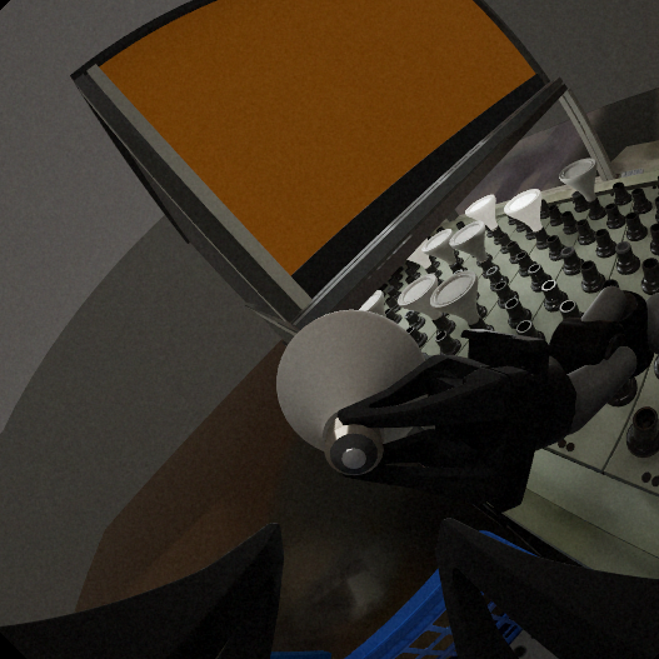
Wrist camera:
the white light bulb at <472, 239> depth estimate = 76.9 cm
more distant: the blue crate at <424, 604> or point <445, 577> = the blue crate at <424, 604>
point <537, 208> depth (from camera) = 65.6 cm
Euclidean the white light bulb at <472, 239>–the blue crate at <424, 604> = 80.6 cm
measured depth of point <479, 301> = 80.1 cm
distance camera to point <639, 465> = 23.3 cm
point <488, 314> distance from lens = 73.5 cm
